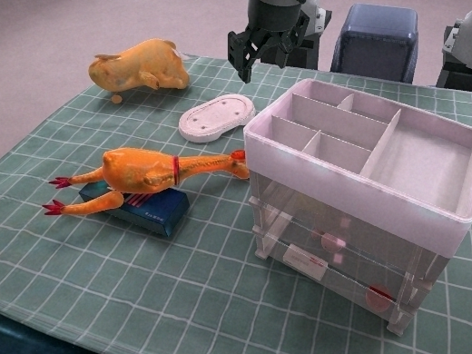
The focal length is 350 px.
Would a 500 mm slot accommodate the white drawers at 328,177 widthwise? Return a boolean.
True
If I drew a straight line from the white drawers at 328,177 to the orange rubber chicken at 116,165, how long would it be?
Roughly 341 mm.
whats closer to the camera the orange rubber chicken at 116,165 or the yellow-orange animal toy at 111,71
Closer: the orange rubber chicken
